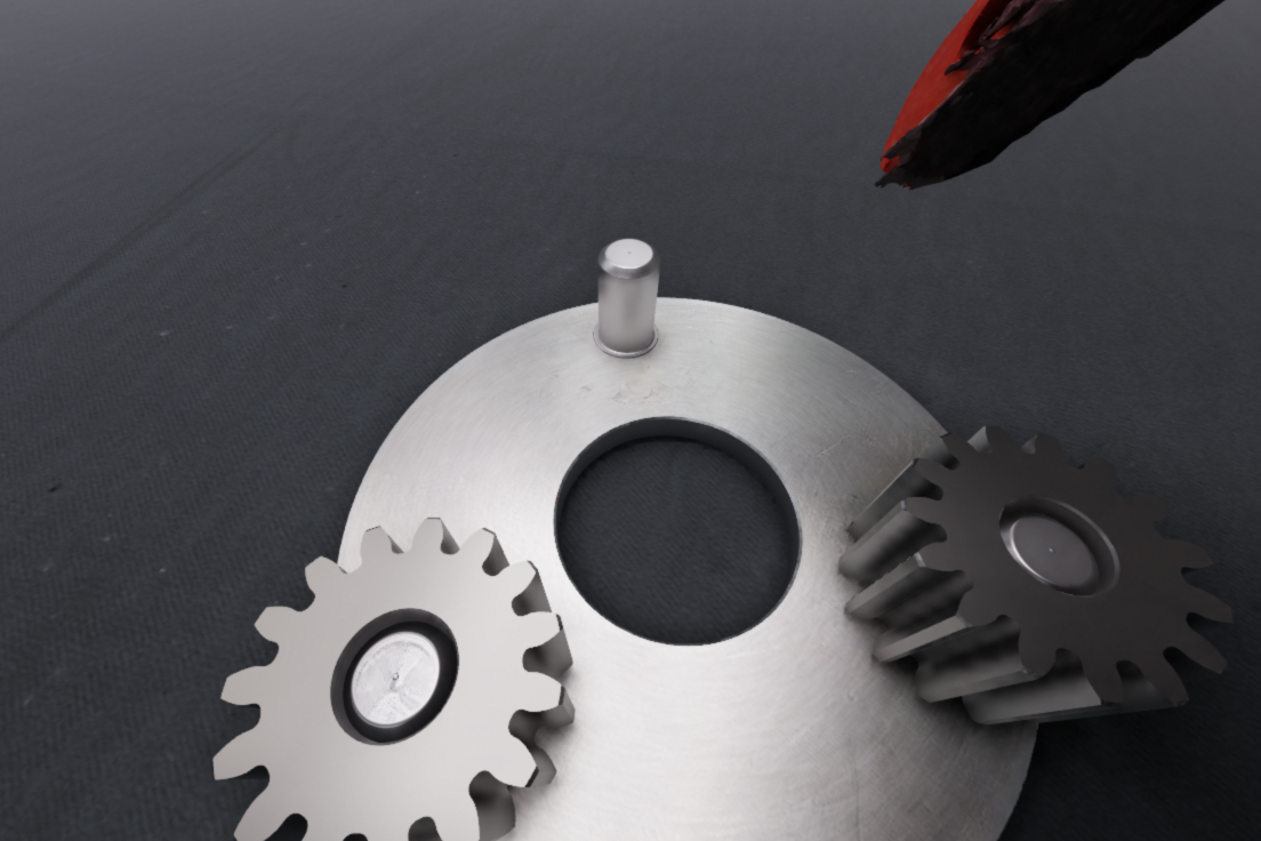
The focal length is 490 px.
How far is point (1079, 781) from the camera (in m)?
0.08
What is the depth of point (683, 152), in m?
0.20
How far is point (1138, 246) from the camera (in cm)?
16.9
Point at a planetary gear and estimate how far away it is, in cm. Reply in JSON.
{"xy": [1078, 647], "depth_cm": 6.3}
